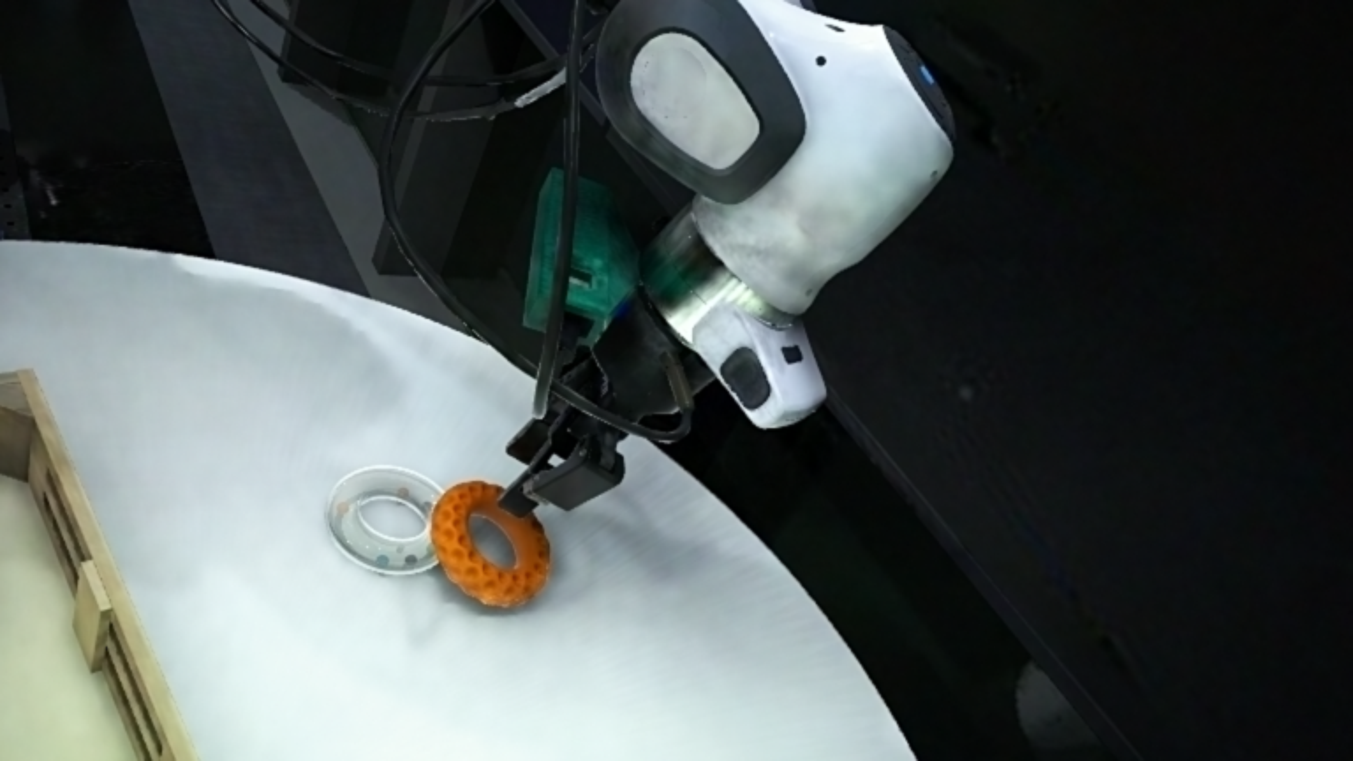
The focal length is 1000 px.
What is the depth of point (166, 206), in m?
0.958
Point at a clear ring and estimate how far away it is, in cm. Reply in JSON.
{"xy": [383, 561], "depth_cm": 60.8}
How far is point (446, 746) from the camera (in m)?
0.551
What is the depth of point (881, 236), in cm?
51.6
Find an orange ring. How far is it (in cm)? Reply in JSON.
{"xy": [534, 546], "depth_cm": 65.9}
